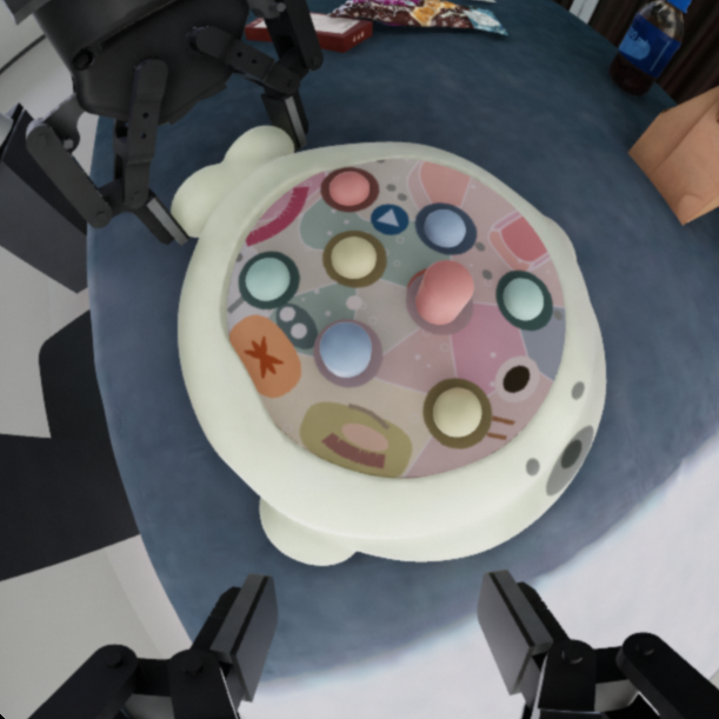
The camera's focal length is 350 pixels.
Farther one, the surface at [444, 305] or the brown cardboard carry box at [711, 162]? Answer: brown cardboard carry box at [711, 162]
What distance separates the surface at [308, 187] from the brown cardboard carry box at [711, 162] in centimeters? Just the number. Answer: 30.7
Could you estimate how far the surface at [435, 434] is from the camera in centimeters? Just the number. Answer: 12.1
